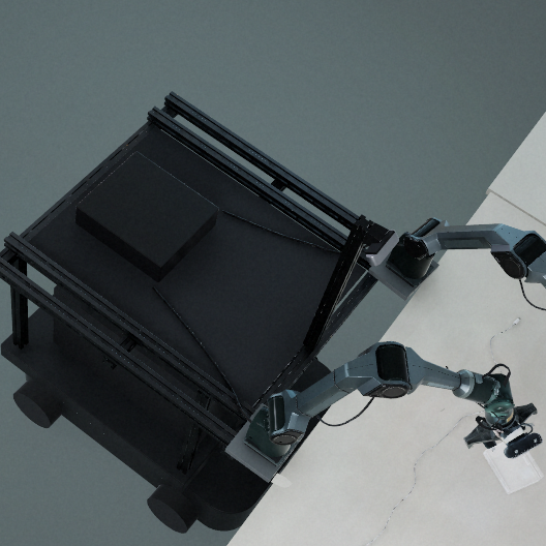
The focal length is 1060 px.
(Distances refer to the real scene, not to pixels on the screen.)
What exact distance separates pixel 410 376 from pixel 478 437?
0.339m

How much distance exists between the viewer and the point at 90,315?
2662 mm

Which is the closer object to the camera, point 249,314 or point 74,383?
point 249,314

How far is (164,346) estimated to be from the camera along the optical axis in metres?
2.386

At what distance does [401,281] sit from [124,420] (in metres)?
0.836

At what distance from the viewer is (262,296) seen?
2536mm

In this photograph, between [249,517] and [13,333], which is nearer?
[249,517]

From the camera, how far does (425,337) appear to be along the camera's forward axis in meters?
2.549

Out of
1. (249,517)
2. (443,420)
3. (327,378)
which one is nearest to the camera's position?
(327,378)

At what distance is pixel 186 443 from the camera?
263.2 centimetres

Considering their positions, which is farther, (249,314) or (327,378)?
(249,314)

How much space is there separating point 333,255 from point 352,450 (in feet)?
1.715

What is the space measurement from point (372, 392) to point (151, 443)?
0.986m

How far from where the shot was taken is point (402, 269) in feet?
8.444

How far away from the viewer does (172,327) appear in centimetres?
244.5

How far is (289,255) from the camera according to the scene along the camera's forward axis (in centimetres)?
261.5

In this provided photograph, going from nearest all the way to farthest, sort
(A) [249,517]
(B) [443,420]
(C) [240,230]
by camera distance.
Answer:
(A) [249,517], (B) [443,420], (C) [240,230]

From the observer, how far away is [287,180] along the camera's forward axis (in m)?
2.715

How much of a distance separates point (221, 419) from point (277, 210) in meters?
0.609

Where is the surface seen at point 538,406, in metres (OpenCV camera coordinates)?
(0.621, 0.314, 2.501)

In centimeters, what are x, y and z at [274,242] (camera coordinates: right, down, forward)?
(0.4, -7.5, 262.9)

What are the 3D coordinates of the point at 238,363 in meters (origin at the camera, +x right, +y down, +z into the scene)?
(-0.079, 0.207, 2.425)

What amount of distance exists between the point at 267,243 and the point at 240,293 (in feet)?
0.543
